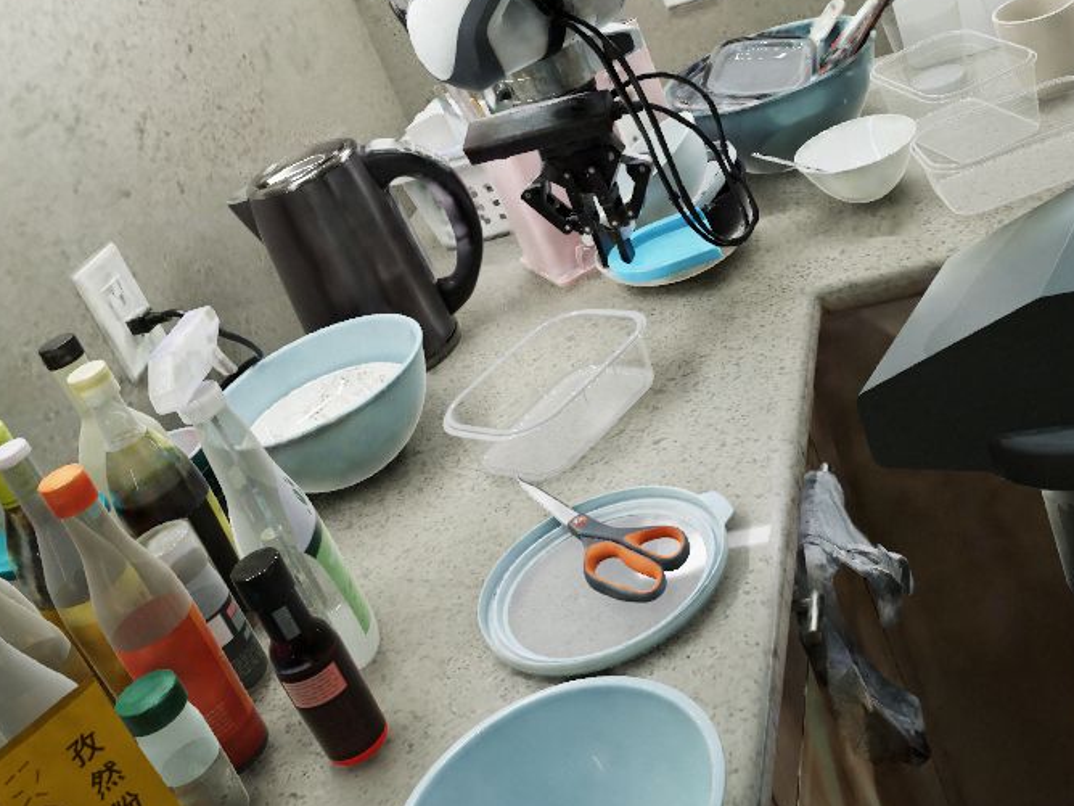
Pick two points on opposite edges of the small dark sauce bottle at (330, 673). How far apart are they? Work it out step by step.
Physical span ≈ 4.6 cm
Endpoints: (289, 698), (353, 660)
Span in pixels = √((353 - 289)² + (698 - 660)²) = 74 px
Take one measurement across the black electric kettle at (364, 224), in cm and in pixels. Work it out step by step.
Physical span ≈ 24.5 cm
Endpoints: (315, 143), (438, 347)
Span in pixels = √((438 - 315)² + (347 - 143)²) = 238 px
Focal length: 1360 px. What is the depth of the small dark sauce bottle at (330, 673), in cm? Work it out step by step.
Depth = focal length × physical span / span in pixels = 1360 × 4.6 / 74 = 84.5 cm
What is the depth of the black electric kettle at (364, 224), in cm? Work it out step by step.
Depth = focal length × physical span / span in pixels = 1360 × 24.5 / 238 = 140.0 cm
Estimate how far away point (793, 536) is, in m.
0.979
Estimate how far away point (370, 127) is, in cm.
184.5
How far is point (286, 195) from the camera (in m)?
1.331
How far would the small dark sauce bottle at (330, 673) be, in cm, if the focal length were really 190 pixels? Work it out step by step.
Depth = focal length × physical span / span in pixels = 190 × 4.6 / 74 = 11.8 cm
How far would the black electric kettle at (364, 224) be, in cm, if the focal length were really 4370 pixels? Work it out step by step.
Depth = focal length × physical span / span in pixels = 4370 × 24.5 / 238 = 449.9 cm
